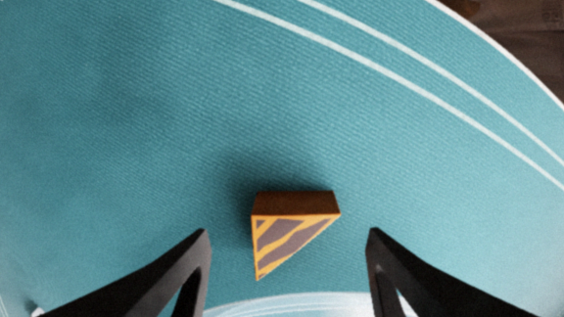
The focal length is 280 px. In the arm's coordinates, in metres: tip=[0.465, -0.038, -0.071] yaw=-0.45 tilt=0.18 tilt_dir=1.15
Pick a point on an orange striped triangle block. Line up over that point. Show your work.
Orange striped triangle block: at (295, 216)
Going straight down, the gripper lands at: (288, 216)
Offset right in the picture ≈ 0.003 m
Offset up in the picture ≈ 0.000 m
Picture right, in the arm's axes = (cos(yaw), sin(yaw)) = (cos(-0.45), sin(-0.45)) = (0.900, -0.435)
Picture up, in the arm's axes = (-sin(yaw), cos(yaw)) = (0.435, 0.900)
Move = offset right · picture right + offset up · picture up = 0.003 · (0.900, -0.435) + 0.000 · (0.435, 0.900) = (0.003, -0.001) m
New position = tip + move = (0.465, -0.038) + (0.003, -0.001) = (0.468, -0.039) m
Length of the move = √(0.003² + (-0.001)²) = 0.003 m
Lined up before moving (within 0.02 m)? 0.003 < 0.02, so yes
